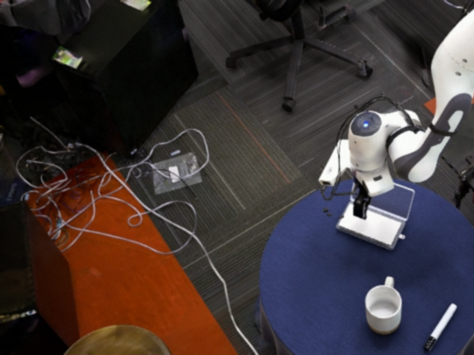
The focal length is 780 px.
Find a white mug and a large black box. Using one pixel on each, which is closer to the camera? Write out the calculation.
White mug: at (385, 322), depth ≈ 187.8 cm
Large black box: at (131, 67), depth ≈ 300.1 cm
Comparison: 187.8 < 300.1
Closer: white mug
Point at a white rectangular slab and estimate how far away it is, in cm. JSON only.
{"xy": [377, 228], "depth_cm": 210.5}
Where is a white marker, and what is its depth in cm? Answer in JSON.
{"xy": [442, 323], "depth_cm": 194.1}
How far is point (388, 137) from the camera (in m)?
1.78
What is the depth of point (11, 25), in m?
2.85
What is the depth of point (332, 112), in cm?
331.9
